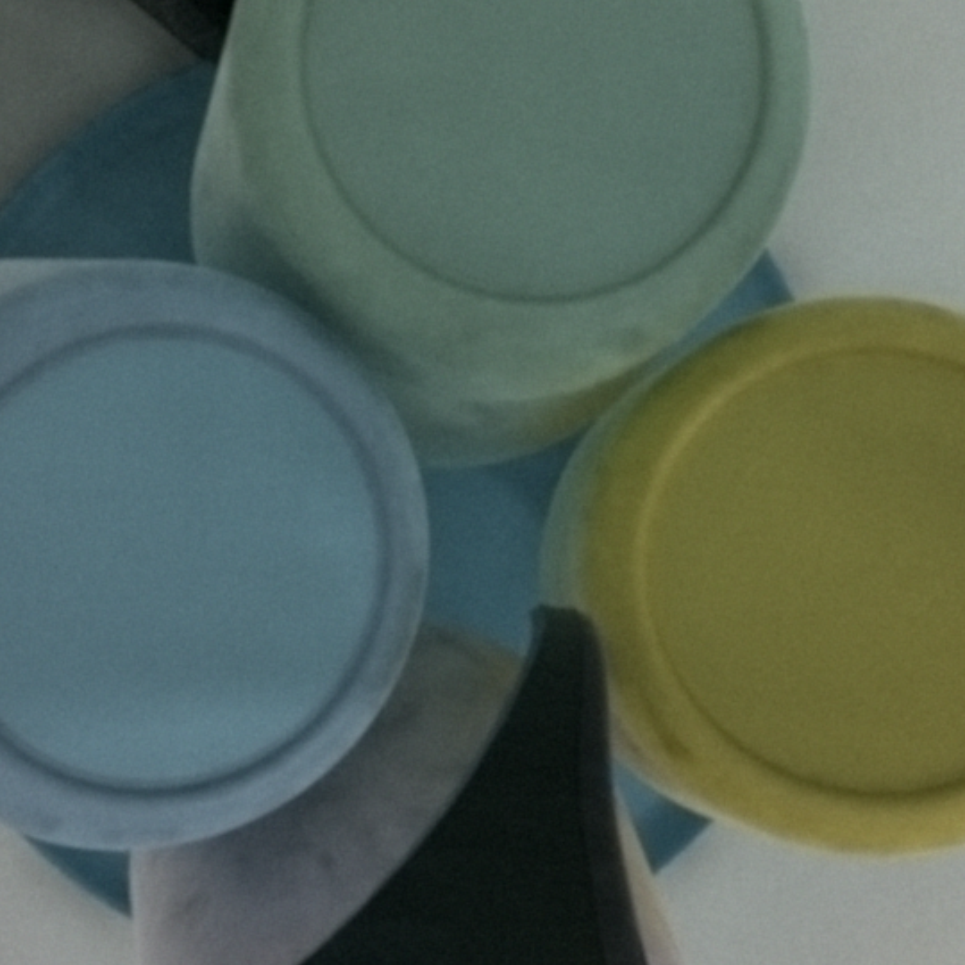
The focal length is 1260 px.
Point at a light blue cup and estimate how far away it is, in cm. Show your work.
Location: (193, 572)
Edge pixels: (88, 259), (88, 848)
Size in pixels = 848 - 259 = 589 px
Actual size ≈ 5.2 cm
Depth = focal length × actual size / size in pixels = 1260 × 5.2 / 589 = 11.1 cm
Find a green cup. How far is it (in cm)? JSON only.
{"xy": [449, 58], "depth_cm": 11.6}
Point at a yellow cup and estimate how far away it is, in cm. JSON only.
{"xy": [769, 562], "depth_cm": 12.7}
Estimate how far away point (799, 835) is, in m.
0.12
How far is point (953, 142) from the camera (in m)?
0.27
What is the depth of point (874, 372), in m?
0.13
